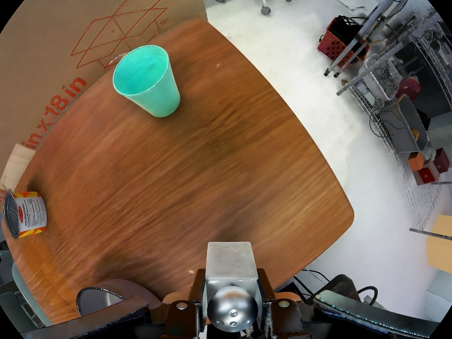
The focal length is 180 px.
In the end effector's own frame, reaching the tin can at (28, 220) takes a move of 26.6 centimetres left, 0.6 centimetres up and 3.0 centimetres forward.
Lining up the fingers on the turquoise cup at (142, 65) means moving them 8.0 centimetres left and 17.0 centimetres up.
